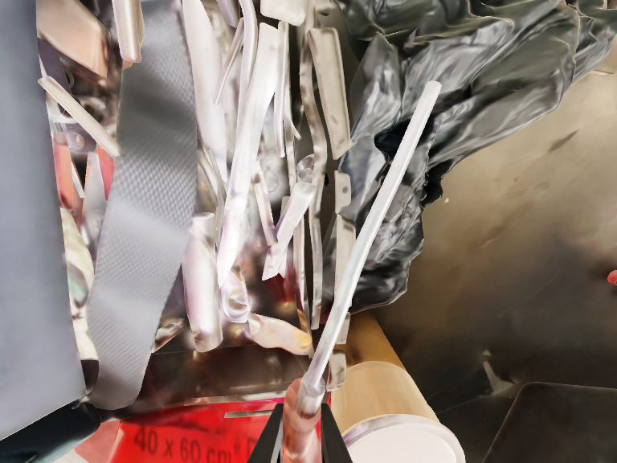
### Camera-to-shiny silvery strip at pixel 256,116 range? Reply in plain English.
The depth is 0.14m.

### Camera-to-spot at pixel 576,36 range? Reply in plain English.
The depth is 0.15m.

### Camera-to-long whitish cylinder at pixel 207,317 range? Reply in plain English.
The depth is 0.18m.

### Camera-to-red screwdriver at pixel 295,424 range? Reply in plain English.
The depth is 0.10m.

